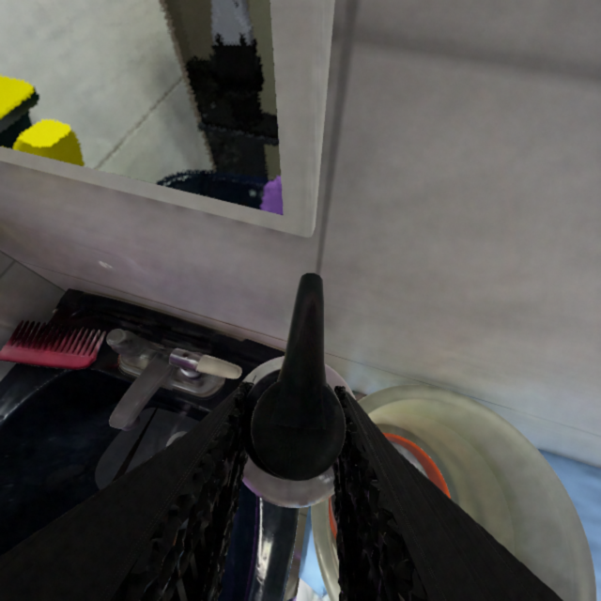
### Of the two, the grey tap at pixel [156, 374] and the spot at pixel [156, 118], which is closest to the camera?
the spot at pixel [156, 118]

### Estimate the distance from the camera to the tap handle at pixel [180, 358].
0.310 meters

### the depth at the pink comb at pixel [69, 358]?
0.386 meters

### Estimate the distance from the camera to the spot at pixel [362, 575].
0.064 meters

